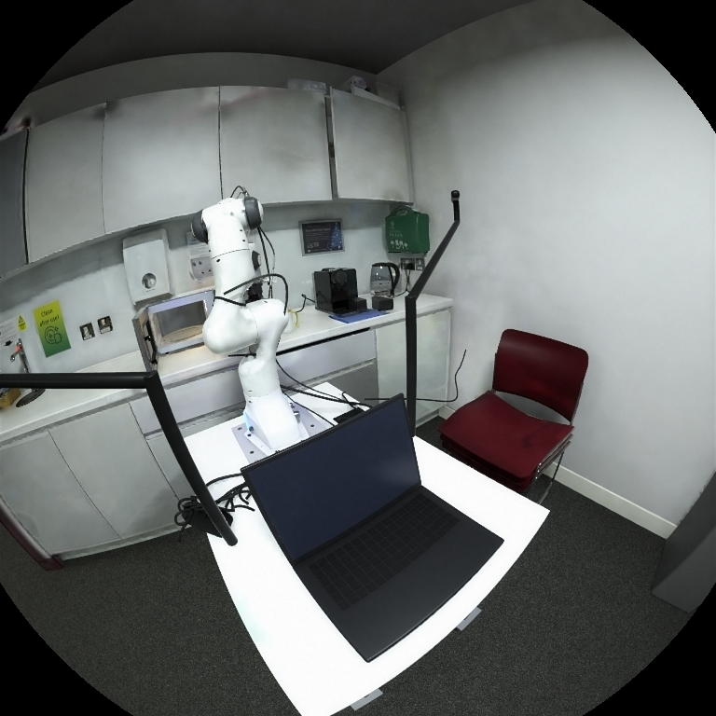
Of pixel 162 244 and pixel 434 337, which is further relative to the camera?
pixel 434 337

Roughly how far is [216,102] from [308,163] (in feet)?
2.033

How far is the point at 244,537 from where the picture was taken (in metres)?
0.505

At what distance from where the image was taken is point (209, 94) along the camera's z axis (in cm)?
88.0

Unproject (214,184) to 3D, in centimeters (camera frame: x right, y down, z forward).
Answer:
(-67.9, -82.5, 109.5)

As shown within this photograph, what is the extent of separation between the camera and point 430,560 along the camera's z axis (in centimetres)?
41.8

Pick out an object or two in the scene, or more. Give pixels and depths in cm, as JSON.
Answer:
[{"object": "drawer", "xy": [351, 349], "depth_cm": 144.6}, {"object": "cupboard door", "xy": [182, 170], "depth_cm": 98.1}, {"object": "laptop", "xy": [386, 564], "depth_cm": 42.3}, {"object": "cabinet door", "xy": [56, 489], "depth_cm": 72.4}]

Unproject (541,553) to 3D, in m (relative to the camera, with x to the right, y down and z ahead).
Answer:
(0.861, 0.918, 0.960)

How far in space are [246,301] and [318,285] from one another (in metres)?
0.482

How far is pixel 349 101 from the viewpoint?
1225 millimetres

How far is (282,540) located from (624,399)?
1.497 metres

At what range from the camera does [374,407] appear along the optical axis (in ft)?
1.708

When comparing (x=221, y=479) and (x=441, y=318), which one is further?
(x=441, y=318)

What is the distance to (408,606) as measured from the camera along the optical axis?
0.341 m

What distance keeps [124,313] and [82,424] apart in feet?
2.293

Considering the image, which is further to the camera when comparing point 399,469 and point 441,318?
point 441,318

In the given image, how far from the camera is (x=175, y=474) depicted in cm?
109.1

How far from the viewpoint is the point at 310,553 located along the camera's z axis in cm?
44.8
